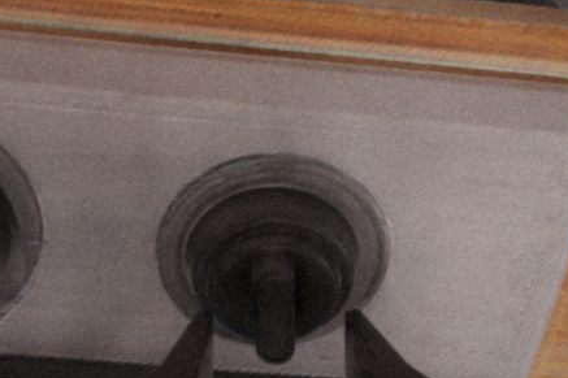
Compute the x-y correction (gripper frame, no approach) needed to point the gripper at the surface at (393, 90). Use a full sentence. To center the surface at (393, 90) on the tool axis, the gripper moves 2.3 cm to the right and 4.8 cm up.
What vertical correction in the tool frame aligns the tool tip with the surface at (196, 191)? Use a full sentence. In the gripper frame, the vertical correction needed to align with the surface at (196, 191) is 2.7 cm up.
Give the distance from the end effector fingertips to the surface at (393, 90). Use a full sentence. From the end effector fingertips to the surface at (393, 90) it is 5.4 cm.
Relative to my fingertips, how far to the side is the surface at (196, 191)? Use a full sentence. Laterally, the surface at (196, 191) lies away from the gripper tips by 1.6 cm to the left.
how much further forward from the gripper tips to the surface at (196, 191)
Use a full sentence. Along where the gripper points, the separation between its tips and the surface at (196, 191) is 1.1 cm.
